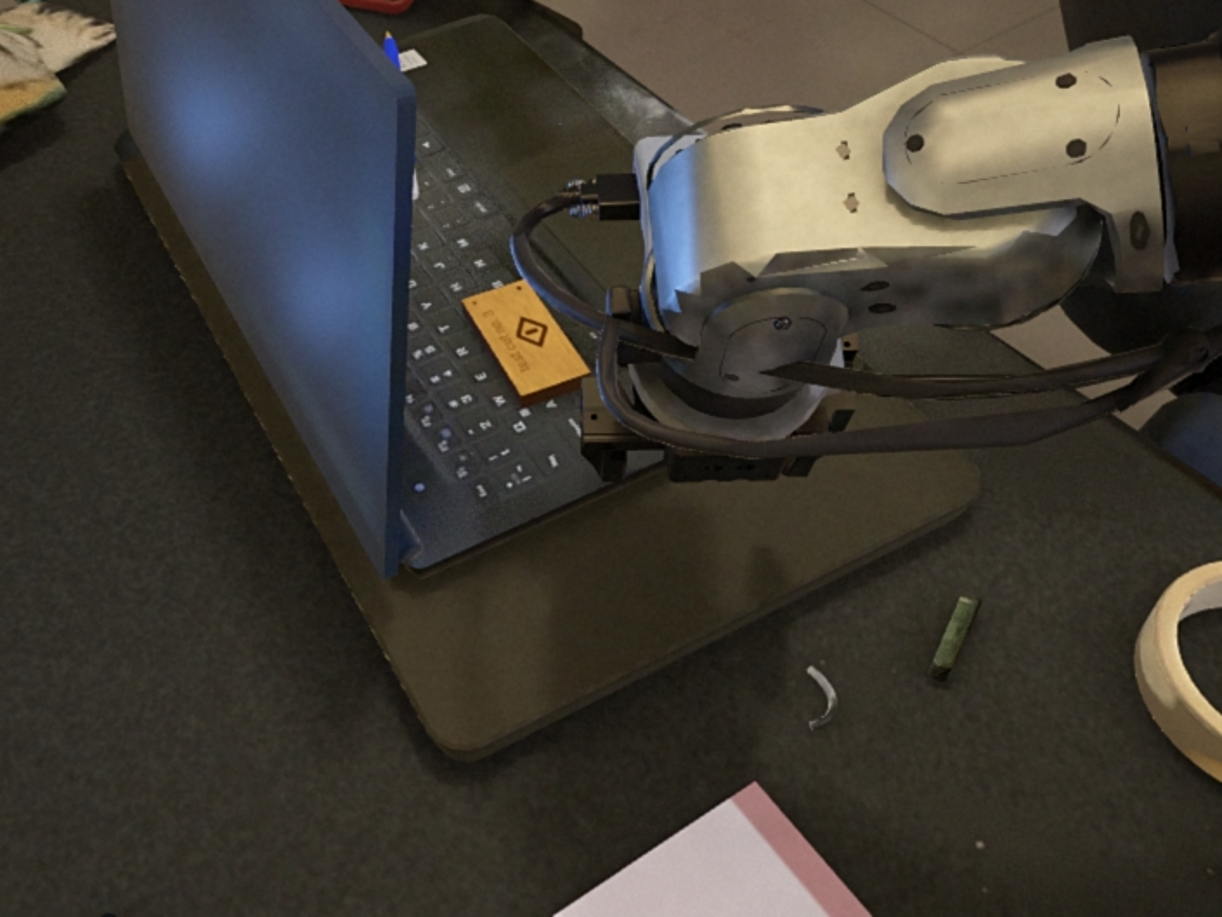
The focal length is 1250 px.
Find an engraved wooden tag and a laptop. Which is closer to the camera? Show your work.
Engraved wooden tag: pixel (512, 321), depth ≈ 57.8 cm
Laptop: pixel (278, 58), depth ≈ 43.0 cm
Depths: 43.0 < 57.8
Answer: laptop
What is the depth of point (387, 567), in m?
0.49
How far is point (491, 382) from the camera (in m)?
0.56
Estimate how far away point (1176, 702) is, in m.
0.45
